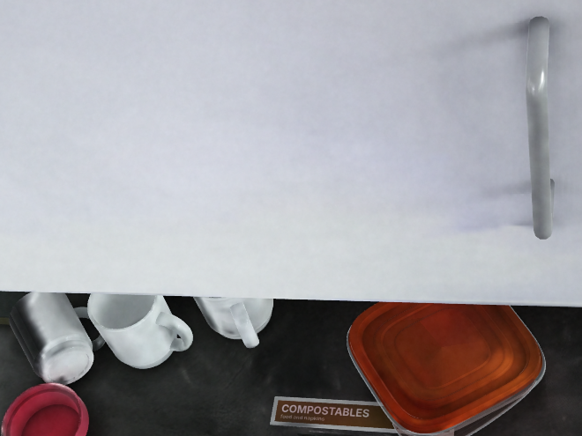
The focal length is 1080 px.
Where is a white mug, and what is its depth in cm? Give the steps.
Location: (121, 323)
Edge pixels: (107, 343), (165, 302)
Size in the image = √((165 - 107)² + (343 - 302)²) = 71 px
Real size ≈ 7.6 cm
Distance from the camera = focal length · real size / size in the image = 1080 · 7.6 / 71 = 115.6 cm
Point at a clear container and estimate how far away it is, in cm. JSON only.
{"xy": [477, 424], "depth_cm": 97.4}
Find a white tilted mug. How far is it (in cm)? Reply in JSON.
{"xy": [38, 334], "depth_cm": 116.9}
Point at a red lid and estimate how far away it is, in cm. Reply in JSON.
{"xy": [61, 432], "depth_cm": 116.2}
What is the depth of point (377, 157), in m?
0.50
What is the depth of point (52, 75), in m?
0.51
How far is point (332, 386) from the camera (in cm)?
109.6
